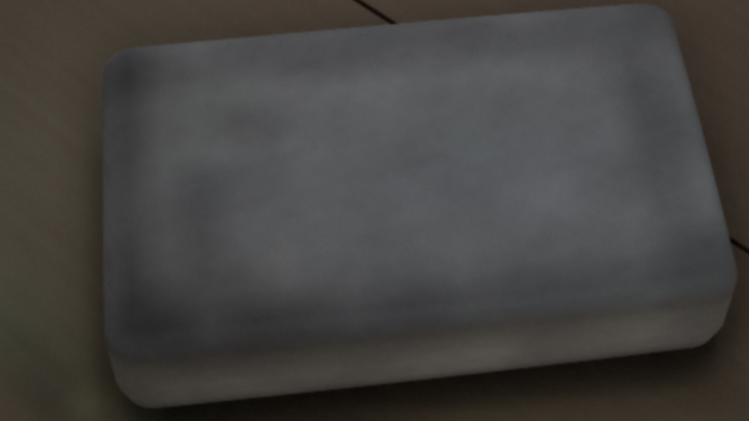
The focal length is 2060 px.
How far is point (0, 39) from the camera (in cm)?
37.4
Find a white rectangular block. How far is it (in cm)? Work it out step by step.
Location: (583, 194)
Edge pixels: (102, 232), (713, 171)
Apparent span = sqrt((713 - 102)**2 + (232 - 171)**2) = 614 px
Actual span ~ 9.7 cm
Depth = focal length * actual span / apparent span = 2060 * 9.7 / 614 = 32.5 cm
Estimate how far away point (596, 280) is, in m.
0.316
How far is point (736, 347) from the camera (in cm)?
33.3
